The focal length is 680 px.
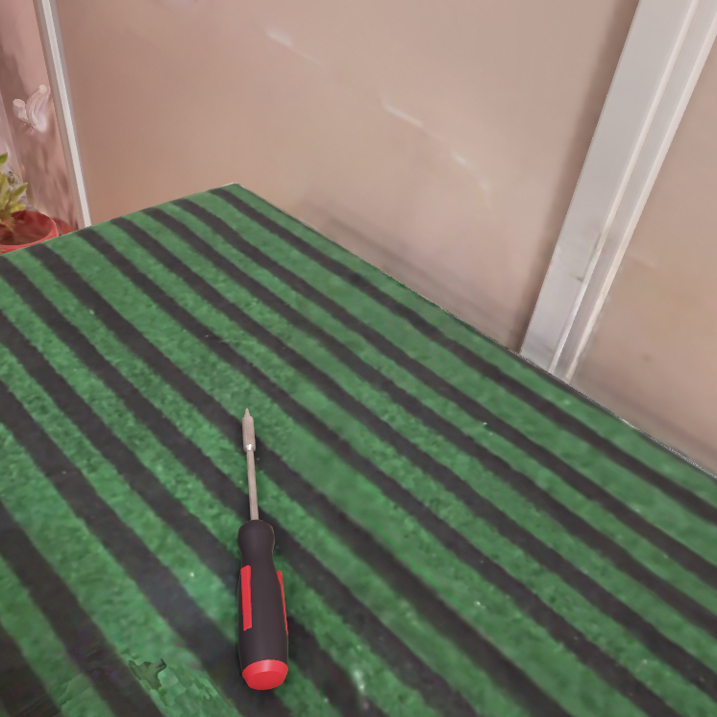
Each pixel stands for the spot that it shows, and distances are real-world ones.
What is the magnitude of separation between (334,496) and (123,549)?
0.474ft

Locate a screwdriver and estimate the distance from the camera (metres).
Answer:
[266,657], 0.352 metres

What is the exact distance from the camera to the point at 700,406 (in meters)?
0.61

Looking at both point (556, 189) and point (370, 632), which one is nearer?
point (370, 632)

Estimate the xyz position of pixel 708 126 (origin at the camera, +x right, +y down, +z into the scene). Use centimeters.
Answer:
(26.5, -17.4, 52.8)

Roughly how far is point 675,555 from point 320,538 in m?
0.25

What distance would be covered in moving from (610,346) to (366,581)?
0.37m

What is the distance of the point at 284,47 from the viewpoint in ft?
2.87

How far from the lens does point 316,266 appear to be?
2.309ft

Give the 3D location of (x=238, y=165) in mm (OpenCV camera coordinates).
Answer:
(-182, -292, 1058)

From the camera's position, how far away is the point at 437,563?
0.44 m

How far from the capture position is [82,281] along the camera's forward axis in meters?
0.64

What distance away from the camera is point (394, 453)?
0.52 m

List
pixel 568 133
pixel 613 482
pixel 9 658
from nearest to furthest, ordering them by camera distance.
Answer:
1. pixel 9 658
2. pixel 613 482
3. pixel 568 133

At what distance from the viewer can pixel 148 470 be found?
0.48 metres

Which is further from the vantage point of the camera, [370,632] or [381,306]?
[381,306]

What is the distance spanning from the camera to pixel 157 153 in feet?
4.11

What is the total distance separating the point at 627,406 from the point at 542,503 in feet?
0.76
